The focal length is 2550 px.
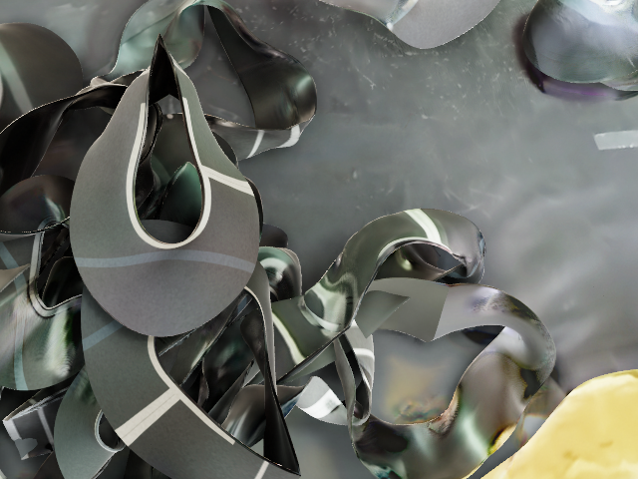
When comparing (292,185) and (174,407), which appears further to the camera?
(292,185)

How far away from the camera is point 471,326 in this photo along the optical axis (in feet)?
7.31

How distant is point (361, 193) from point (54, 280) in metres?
0.30

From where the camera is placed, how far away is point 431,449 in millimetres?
2185

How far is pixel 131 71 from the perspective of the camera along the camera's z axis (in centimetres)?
235.0

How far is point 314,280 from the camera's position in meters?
2.28

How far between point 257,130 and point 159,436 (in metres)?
0.34

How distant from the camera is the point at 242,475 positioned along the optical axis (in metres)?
2.05

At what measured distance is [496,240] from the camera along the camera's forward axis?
7.521 feet

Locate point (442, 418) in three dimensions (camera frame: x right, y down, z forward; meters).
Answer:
(0.106, 0.154, 2.193)

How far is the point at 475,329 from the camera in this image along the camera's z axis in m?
2.26

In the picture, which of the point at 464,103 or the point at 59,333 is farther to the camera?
the point at 464,103

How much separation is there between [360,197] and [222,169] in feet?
0.62

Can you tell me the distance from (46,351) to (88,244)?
102mm

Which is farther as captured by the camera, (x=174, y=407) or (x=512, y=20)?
(x=512, y=20)

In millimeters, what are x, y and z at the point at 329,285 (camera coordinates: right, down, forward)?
(9, 40, 2196)

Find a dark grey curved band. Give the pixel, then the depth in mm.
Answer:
(135, 268), 2109 mm

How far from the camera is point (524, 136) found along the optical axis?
2335 mm
